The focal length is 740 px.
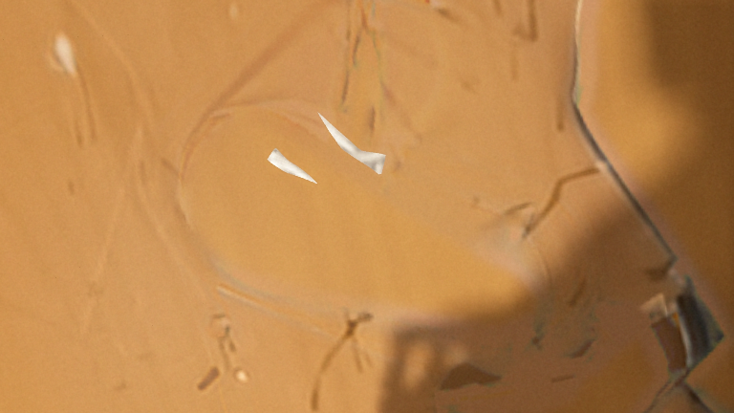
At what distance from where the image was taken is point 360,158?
0.210 m

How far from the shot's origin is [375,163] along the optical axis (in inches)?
8.27

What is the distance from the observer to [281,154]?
0.210 m

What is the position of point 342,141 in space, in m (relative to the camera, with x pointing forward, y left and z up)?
(0.209, 0.007, 0.018)

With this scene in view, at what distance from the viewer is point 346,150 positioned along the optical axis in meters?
0.210

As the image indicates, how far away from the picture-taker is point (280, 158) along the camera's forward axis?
21.0cm

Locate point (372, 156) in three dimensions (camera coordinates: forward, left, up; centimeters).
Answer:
(21.0, -0.1, 1.4)

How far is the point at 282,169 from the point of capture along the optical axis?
0.690 feet

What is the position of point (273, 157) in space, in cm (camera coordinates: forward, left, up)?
(20.9, 2.6, 1.4)

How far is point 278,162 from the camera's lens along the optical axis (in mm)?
210

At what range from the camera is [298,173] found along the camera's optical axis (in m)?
0.210

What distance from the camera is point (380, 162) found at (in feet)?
0.689
